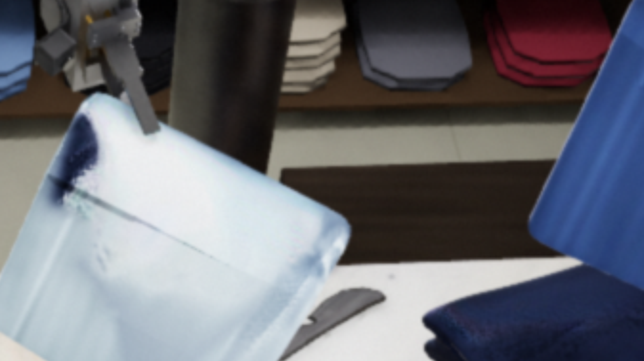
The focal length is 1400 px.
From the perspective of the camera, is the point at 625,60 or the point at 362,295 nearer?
the point at 625,60

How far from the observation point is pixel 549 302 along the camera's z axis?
1.21 m

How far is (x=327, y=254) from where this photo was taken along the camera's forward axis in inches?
37.94

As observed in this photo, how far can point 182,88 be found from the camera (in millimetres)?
1707

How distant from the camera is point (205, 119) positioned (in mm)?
1716

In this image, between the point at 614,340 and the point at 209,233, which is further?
the point at 614,340

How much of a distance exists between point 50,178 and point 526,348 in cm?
44.2

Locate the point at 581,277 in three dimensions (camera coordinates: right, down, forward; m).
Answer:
(0.226, 0.085, 1.234)

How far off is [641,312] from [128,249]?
0.46 m

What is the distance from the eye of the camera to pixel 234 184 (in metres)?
0.96

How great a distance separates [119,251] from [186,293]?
0.175 feet

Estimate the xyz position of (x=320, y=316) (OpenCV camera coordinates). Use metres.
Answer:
(-0.002, 0.140, 1.447)

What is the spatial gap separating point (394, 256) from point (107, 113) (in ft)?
6.33

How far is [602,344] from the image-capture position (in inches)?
45.26

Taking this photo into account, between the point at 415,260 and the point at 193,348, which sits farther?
the point at 415,260

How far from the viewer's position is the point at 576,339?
115.9cm

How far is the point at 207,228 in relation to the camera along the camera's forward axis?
0.94 m
